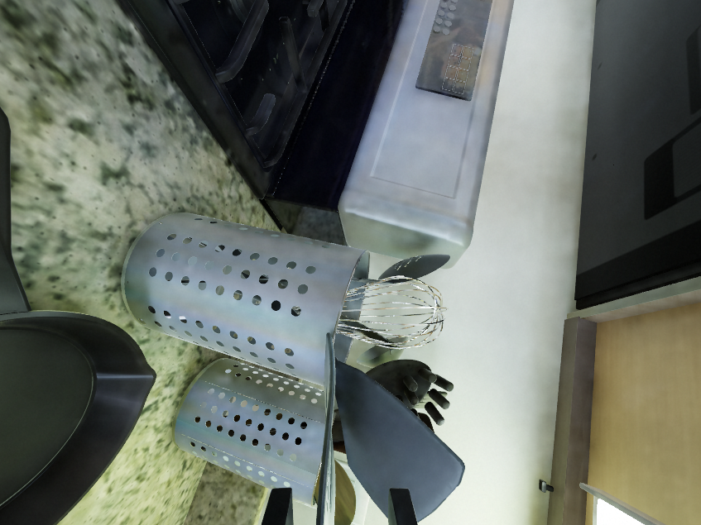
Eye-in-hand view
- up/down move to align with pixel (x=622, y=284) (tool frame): 2 inches up
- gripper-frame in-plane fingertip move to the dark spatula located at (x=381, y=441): 1 inch right, 2 inches down
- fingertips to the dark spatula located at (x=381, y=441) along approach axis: 3 inches
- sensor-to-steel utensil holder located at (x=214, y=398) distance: 12 inches
